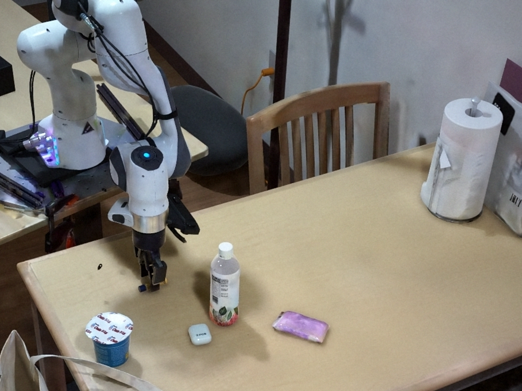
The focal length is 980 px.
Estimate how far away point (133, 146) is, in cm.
213.5
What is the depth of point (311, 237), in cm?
244.7
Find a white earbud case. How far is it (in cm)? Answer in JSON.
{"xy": [200, 337], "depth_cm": 213.2}
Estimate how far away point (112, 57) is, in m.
1.987
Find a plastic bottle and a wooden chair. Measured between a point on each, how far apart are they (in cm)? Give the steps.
Plastic bottle: pixel (223, 296), depth ~ 212.9 cm
Wooden chair: pixel (302, 103), depth ~ 278.9 cm
Gap in the image plane ~ 54.5 cm
Depth gap = 278.9 - 212.9 = 66.0 cm
Straight-line distance = sqrt(gap in the image plane**2 + depth gap**2) = sqrt(54.5**2 + 66.0**2) = 85.6 cm
